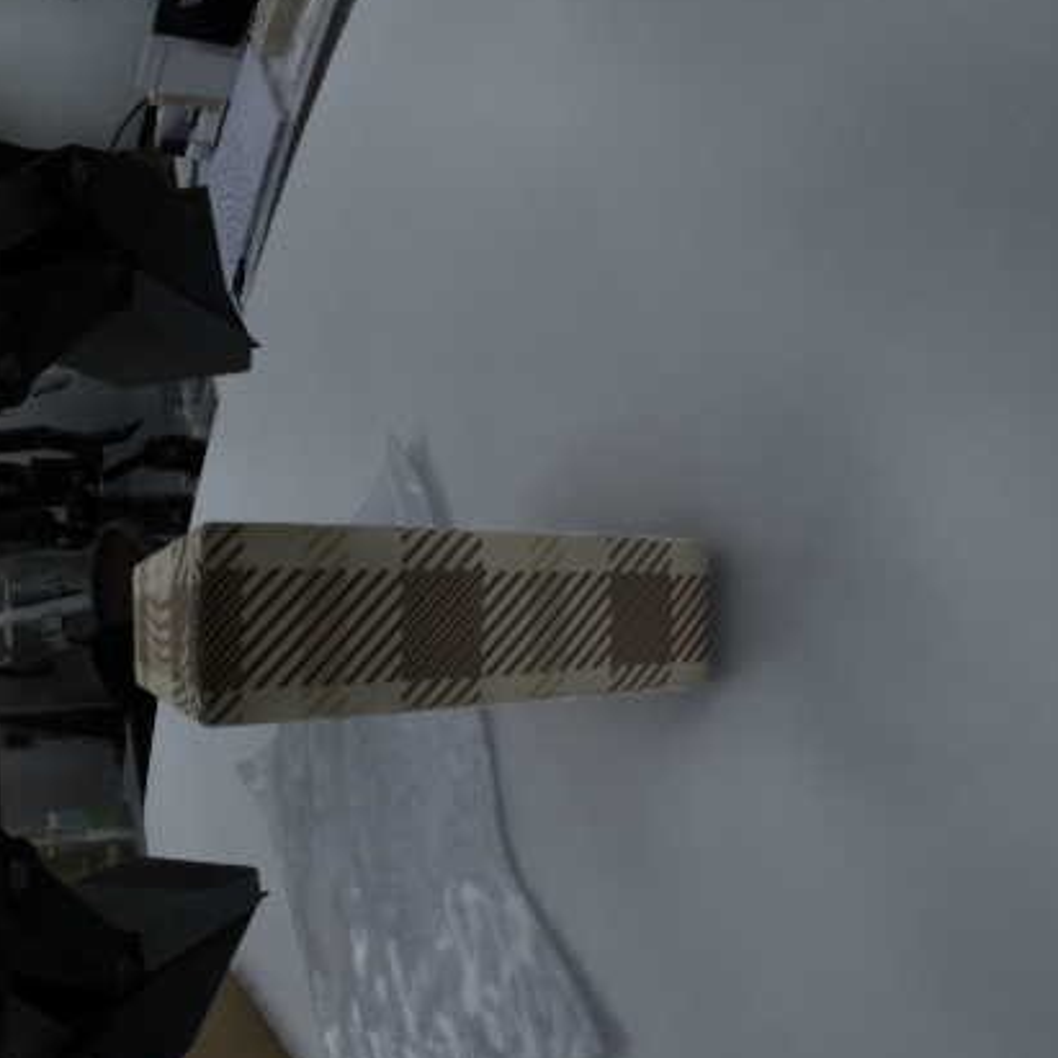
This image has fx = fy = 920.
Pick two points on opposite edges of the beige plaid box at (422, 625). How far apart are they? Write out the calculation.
Actual size ≈ 3.1 cm
Opposite edges: (422, 527), (422, 710)
Size in the image = 710 − 527 = 183 px
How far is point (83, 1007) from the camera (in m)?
0.104
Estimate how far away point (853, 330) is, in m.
0.159
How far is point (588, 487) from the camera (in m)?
0.228
